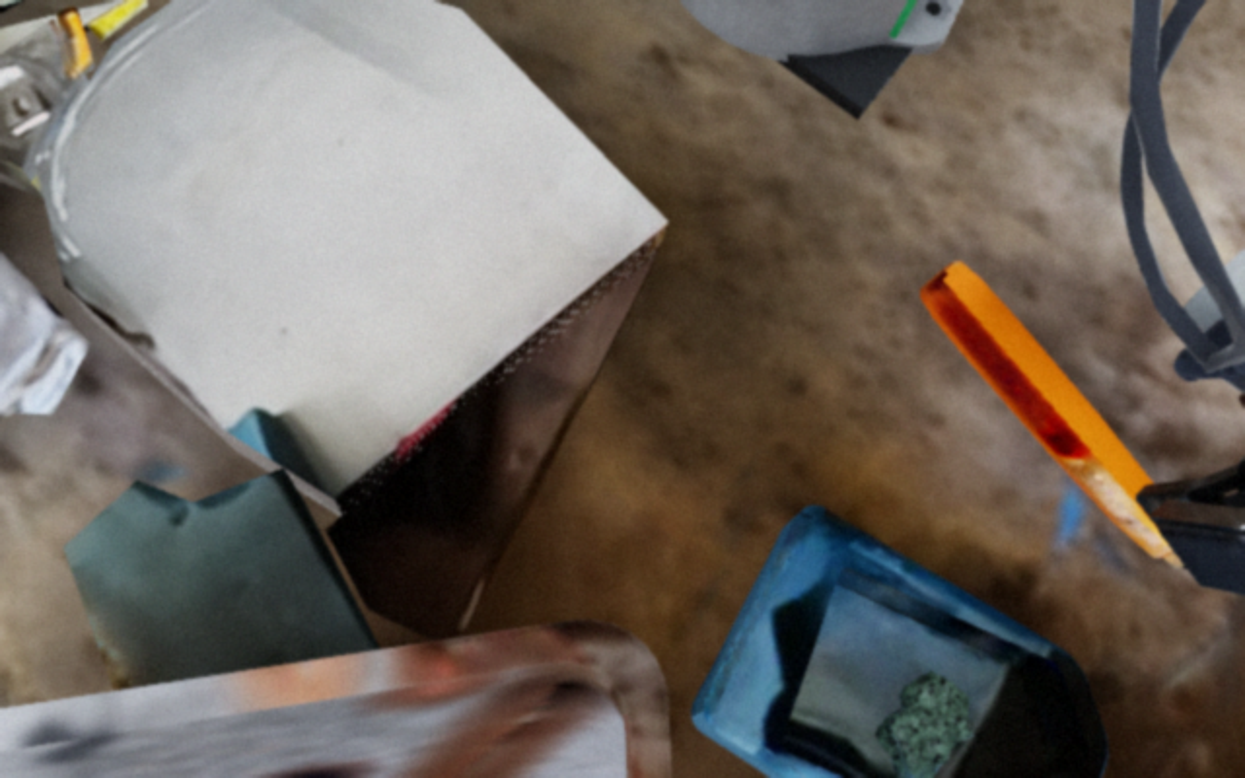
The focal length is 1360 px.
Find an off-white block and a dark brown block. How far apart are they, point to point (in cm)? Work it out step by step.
Off-white block: at (372, 220), depth: about 59.5 cm
Dark brown block: at (417, 518), depth: about 58.2 cm
Difference in the image plane: about 13.1 cm
Depth difference = 59.5 - 58.2 = 1.3 cm
Total distance = sqrt(difference in the image plane^2 + depth difference^2) = sqrt(13.1^2 + 1.3^2) = 13.2 cm
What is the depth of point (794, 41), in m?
0.667
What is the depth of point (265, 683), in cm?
33.3
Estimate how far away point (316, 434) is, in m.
0.565
